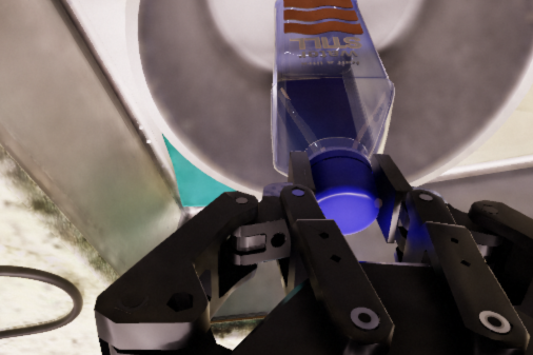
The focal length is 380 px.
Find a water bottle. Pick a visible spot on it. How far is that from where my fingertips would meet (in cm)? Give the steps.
Where the fingertips would meet: pixel (335, 175), depth ~ 17.4 cm
Water bottle: pixel (352, 93), depth ~ 17.5 cm
Forward = object depth - fingertip depth = 17.5 - 17.4 = 0.1 cm
Right of the fingertips ~ 0.8 cm
Down from the fingertips ~ -3.7 cm
Distance = sqrt(forward**2 + right**2 + down**2) = sqrt(0.1**2 + 0.8**2 + (-3.7)**2) = 3.8 cm
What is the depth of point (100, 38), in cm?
32.2
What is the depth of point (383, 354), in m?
0.071
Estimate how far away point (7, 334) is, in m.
0.329
